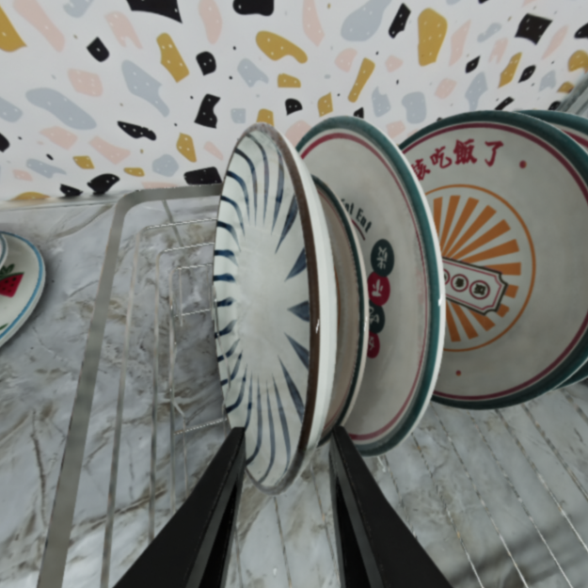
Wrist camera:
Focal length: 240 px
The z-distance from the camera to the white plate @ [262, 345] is 15 cm.
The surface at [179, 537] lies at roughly 5 cm from the camera.
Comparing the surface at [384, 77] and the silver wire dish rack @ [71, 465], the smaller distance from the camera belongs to the silver wire dish rack @ [71, 465].
